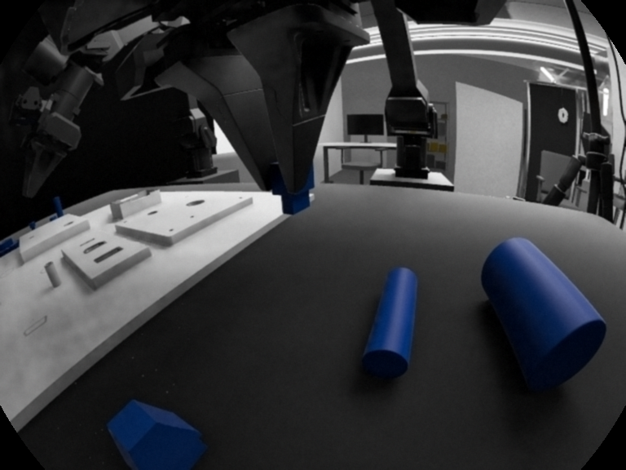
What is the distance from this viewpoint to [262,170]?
0.112 metres

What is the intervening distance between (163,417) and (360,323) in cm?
7.9

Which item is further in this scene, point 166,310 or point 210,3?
point 166,310

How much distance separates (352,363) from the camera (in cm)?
7.6

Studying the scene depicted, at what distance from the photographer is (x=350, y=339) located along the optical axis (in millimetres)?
87

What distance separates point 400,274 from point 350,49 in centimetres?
10.3

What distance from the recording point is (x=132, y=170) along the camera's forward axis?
1136 mm

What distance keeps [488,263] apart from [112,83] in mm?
1654

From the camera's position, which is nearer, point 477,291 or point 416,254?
point 477,291

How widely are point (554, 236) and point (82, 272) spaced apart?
38.0 centimetres

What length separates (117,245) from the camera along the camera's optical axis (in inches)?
5.69

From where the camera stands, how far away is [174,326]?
0.093m

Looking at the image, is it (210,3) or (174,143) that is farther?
(174,143)

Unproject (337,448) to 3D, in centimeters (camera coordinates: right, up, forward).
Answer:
(0.7, -5.7, 4.8)

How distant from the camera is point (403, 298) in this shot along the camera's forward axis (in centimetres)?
8.5

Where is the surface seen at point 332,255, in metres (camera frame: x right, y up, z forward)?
(0.012, -0.013, 0.150)

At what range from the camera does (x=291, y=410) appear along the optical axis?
0.060 m
